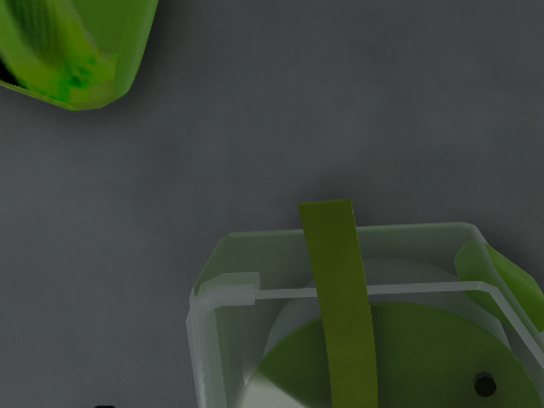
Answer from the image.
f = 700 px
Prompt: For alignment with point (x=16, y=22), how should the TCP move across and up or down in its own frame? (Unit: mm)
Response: left 54; up 60

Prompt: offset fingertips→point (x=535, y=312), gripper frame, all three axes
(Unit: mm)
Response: right 21; up 17; forward 8

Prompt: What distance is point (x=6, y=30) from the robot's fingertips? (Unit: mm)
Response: 83

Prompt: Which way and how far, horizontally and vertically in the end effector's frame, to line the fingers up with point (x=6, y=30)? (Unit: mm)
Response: left 56; up 59

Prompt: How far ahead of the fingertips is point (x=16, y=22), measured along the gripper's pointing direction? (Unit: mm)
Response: 15

